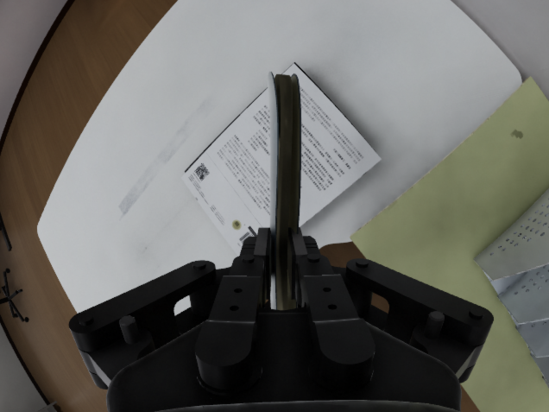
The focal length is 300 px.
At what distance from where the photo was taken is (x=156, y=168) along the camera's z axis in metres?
0.558

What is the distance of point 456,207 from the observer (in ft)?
1.239

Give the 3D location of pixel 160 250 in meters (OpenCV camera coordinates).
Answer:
(-0.234, 0.094, 0.580)

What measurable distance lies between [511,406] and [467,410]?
3.442 feet

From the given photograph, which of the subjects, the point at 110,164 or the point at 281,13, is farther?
the point at 110,164

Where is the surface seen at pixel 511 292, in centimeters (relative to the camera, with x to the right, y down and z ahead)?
(35.9, 13.7, 34.3)

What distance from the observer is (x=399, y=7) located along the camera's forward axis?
37.3cm

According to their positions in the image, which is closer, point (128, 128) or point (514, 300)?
point (514, 300)

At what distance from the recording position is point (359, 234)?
1.410 feet

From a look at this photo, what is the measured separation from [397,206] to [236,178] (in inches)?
9.49

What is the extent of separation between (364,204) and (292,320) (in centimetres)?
38.1

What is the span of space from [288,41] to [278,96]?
377mm

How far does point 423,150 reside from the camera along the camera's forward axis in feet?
1.300

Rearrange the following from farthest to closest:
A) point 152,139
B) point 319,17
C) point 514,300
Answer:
point 152,139 > point 319,17 > point 514,300

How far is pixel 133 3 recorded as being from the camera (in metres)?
1.391

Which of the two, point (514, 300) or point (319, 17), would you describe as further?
point (319, 17)

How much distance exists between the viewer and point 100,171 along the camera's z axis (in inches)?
24.41

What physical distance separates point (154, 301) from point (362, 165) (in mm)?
343

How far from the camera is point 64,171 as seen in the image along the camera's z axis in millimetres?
679

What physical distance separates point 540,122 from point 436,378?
18.76 inches

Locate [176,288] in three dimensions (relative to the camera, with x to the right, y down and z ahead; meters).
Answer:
(-0.032, 0.028, 0.093)

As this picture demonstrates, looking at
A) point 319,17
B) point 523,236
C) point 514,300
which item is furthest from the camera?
point 319,17

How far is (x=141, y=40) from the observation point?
4.559 feet
